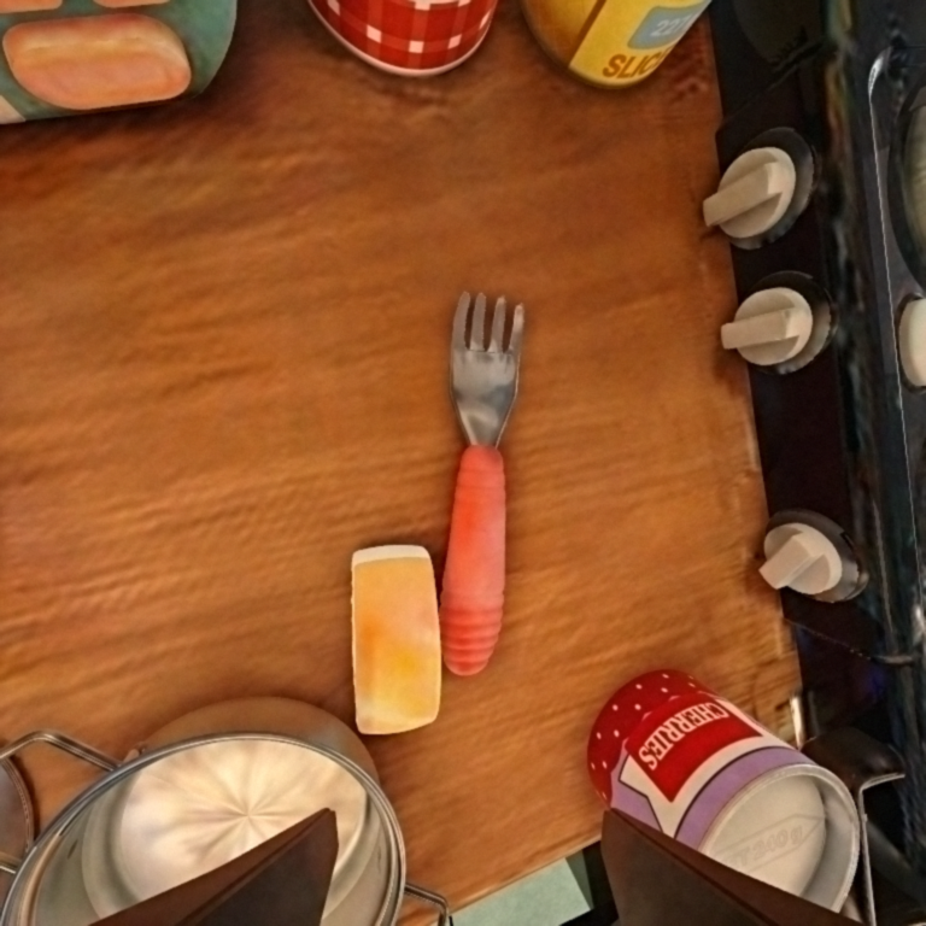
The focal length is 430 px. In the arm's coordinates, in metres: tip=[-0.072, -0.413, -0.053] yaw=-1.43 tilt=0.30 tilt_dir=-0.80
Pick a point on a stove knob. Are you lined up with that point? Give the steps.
Stove knob: at (750, 214)
Spot straight below the gripper: (436, 711)
Error right in the image ≈ 0.119 m
Error up in the image ≈ 0.166 m
Image right, in the arm's axes = (cos(yaw), sin(yaw)) = (cos(-1.43), sin(-1.43)) = (0.140, -0.990)
Image up, in the arm's axes = (-sin(yaw), cos(yaw)) = (0.990, 0.140)
Move = error right × image right + error up × image up = 0.119 × (0.140, -0.990) + 0.166 × (0.990, 0.140) = (0.181, -0.095) m
New position = tip + move = (-0.072, -0.413) + (0.181, -0.095) = (0.109, -0.508) m
Length of the move = √(0.181² + (-0.095)²) = 0.204 m
Lined up (within 0.02 m)? 0.204 ≥ 0.02, so no
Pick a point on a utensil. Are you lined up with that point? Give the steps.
Utensil: at (486, 376)
Spot straight below the gripper: (436, 711)
Error right in the image ≈ 0.023 m
Error up in the image ≈ 0.106 m
Image right, in the arm's axes = (cos(yaw), sin(yaw)) = (cos(-1.43), sin(-1.43)) = (0.140, -0.990)
Image up, in the arm's axes = (-sin(yaw), cos(yaw)) = (0.990, 0.140)
Move = error right × image right + error up × image up = 0.023 × (0.140, -0.990) + 0.106 × (0.990, 0.140) = (0.108, -0.008) m
New position = tip + move = (-0.072, -0.413) + (0.108, -0.008) = (0.036, -0.421) m
Length of the move = √(0.108² + (-0.008)²) = 0.108 m
Lined up (within 0.02 m)? 0.108 ≥ 0.02, so no
